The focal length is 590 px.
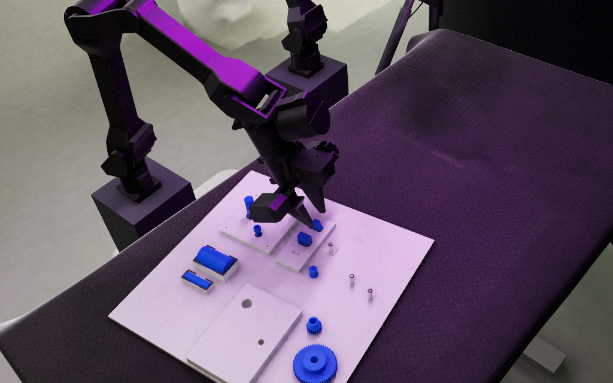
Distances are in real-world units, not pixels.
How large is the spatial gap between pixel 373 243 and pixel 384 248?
2.1 centimetres

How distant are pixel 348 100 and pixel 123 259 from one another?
1.917ft

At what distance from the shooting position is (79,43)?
88.1 cm

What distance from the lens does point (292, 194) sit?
0.917 meters

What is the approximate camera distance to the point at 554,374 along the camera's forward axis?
5.123ft

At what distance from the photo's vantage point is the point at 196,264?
96.9 centimetres

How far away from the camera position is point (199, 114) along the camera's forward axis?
8.493ft

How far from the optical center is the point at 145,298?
94.6 cm

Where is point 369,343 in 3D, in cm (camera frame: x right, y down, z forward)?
(9.0, 22.0, 84.9)

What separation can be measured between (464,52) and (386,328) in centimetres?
78.2

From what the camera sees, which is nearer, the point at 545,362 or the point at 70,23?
the point at 70,23

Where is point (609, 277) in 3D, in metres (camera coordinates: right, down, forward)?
(0.918, 0.260, 1.779)

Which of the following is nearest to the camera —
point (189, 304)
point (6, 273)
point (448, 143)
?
point (189, 304)

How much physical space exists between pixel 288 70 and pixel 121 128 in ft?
1.684

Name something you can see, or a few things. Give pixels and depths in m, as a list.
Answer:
- large blue cylinder (219,263): 0.944 m
- light stand (394,43): 1.550 m

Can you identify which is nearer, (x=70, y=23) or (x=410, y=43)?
(x=70, y=23)

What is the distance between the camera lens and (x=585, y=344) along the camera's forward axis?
5.341 feet

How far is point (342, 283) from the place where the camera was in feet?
3.049
